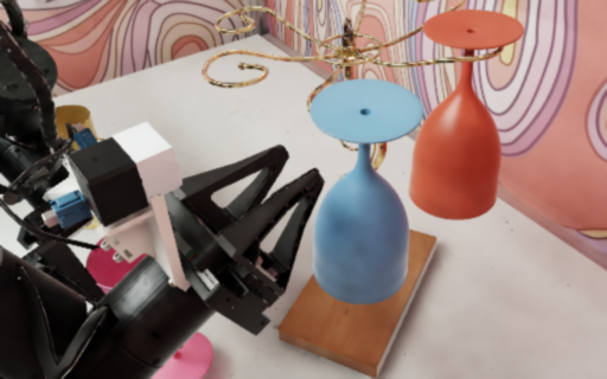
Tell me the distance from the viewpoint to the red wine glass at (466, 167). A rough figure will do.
45 cm
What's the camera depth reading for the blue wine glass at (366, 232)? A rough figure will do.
40 cm
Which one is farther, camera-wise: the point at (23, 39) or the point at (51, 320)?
The point at (23, 39)
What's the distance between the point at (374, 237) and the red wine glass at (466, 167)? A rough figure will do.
12 cm
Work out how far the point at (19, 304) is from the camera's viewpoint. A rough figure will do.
27 cm
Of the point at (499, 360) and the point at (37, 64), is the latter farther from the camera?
No
